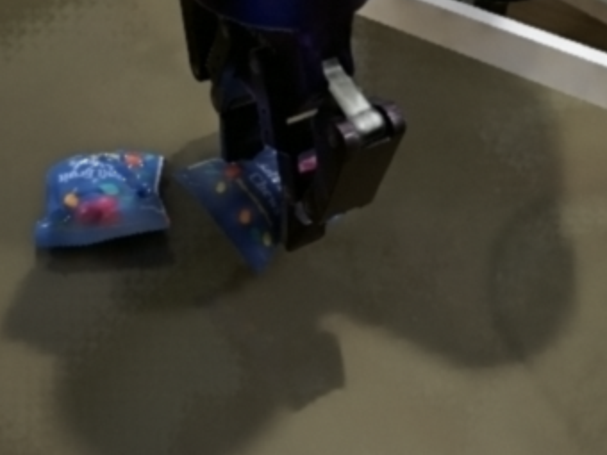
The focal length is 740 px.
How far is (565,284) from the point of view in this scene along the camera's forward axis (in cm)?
39.0

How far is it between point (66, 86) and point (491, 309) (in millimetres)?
313

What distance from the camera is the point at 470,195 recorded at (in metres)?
0.433

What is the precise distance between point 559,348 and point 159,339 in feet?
0.642

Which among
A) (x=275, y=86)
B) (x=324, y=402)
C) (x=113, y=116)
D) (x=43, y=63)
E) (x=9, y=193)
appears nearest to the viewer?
(x=275, y=86)

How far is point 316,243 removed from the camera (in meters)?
0.406

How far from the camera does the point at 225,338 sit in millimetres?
363

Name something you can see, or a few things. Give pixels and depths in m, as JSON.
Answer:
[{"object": "blue sachet", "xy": [131, 198], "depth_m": 0.405}]

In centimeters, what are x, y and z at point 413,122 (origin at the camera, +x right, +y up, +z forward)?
(7.1, 6.8, 47.7)

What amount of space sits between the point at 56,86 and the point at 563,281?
0.344 m

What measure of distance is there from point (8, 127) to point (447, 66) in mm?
297

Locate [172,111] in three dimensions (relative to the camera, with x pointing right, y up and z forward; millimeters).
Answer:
(-86, 76, 480)

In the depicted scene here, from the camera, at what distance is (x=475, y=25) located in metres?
0.646

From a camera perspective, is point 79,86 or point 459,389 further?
point 79,86

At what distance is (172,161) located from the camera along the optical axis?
0.448 metres

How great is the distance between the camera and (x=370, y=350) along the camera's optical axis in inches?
14.18

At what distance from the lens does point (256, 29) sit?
0.285m
